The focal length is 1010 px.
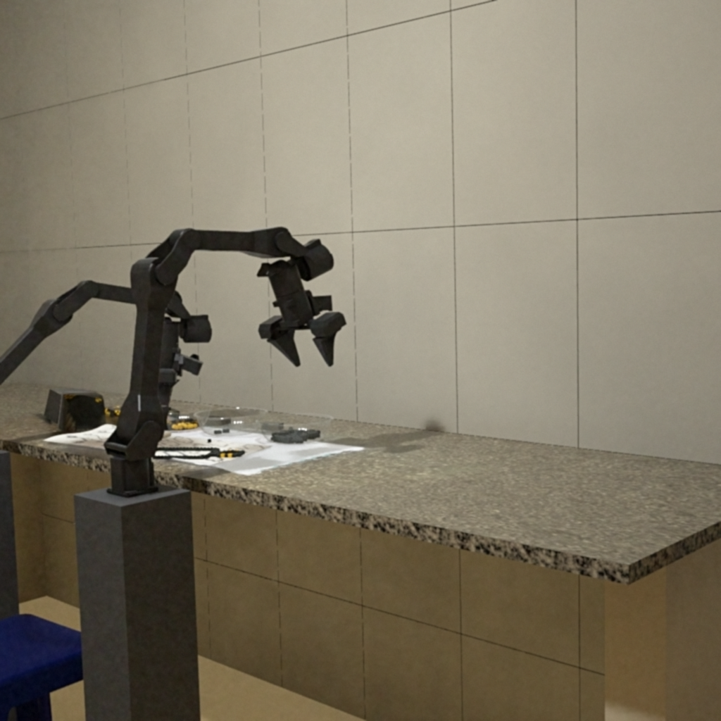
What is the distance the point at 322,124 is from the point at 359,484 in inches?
40.79

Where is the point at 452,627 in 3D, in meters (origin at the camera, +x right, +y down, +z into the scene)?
(0.206, 0.599, 2.260)

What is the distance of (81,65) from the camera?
307.2 cm

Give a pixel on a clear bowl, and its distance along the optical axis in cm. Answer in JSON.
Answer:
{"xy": [320, 423], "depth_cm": 209.6}

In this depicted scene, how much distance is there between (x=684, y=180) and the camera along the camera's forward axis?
5.914 ft

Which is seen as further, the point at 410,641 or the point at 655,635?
the point at 410,641

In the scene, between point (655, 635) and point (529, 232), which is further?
point (529, 232)

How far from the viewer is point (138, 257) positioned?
9.697ft

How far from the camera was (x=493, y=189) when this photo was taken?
2084 millimetres

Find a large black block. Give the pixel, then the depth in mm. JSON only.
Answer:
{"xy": [86, 408], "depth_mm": 2356}

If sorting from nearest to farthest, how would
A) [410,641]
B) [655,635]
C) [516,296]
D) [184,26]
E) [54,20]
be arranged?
[655,635]
[516,296]
[410,641]
[184,26]
[54,20]

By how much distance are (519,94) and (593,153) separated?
0.694 ft

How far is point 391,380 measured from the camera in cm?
232.1

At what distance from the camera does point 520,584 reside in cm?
212.3

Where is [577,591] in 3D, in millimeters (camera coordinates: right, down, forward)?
(437, 464, 2029)

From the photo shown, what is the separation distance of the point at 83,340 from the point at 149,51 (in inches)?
36.50

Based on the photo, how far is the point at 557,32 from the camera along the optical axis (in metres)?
1.952

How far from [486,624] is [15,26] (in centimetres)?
245.5

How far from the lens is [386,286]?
2308 millimetres
